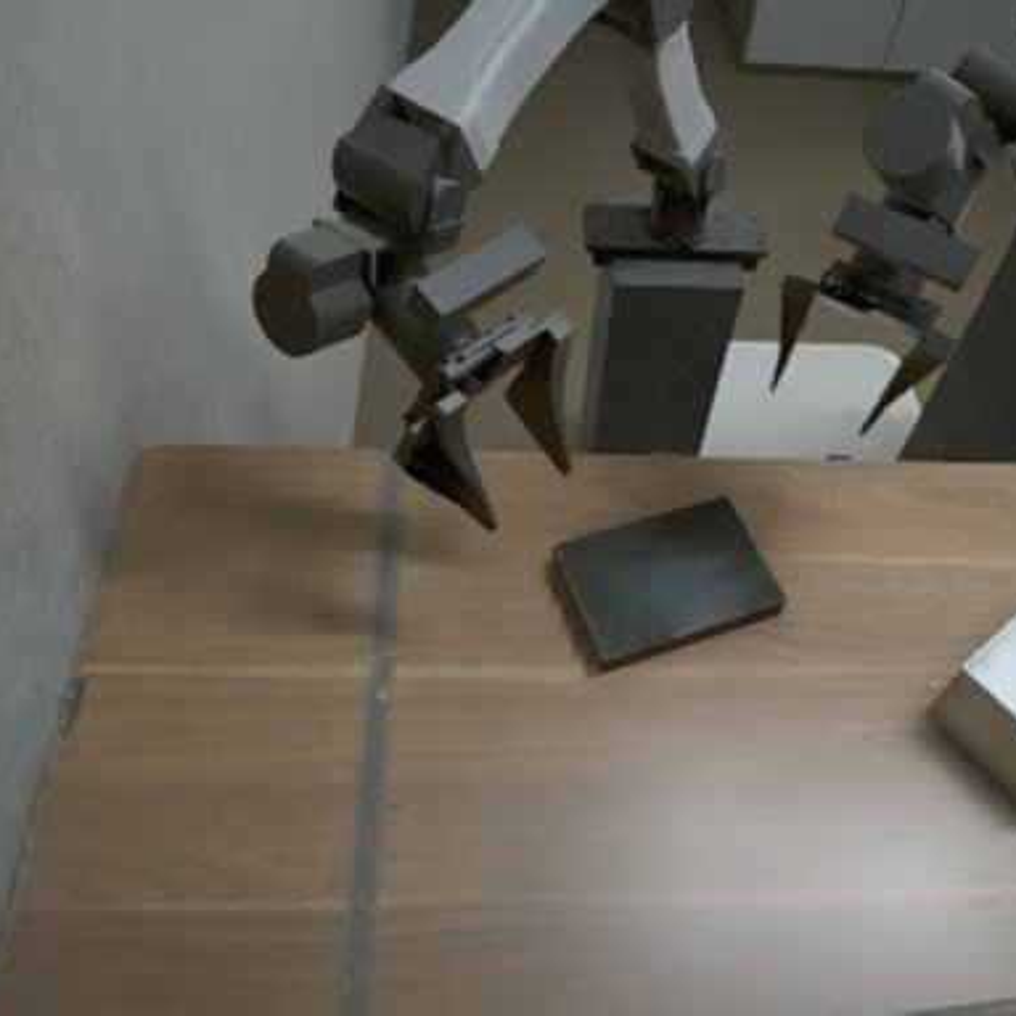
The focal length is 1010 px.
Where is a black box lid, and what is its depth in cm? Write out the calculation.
Position in the image: (628, 620)
Edge pixels: (574, 611), (756, 550)
Size in pixels = √((756 - 574)² + (611 - 550)²) = 192 px
True size ≈ 16.6 cm
Distance from the camera = focal length × true size / size in pixels = 1010 × 16.6 / 192 = 87.3 cm
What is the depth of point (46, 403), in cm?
72.1
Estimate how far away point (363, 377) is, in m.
2.12
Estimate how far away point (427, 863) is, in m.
0.71
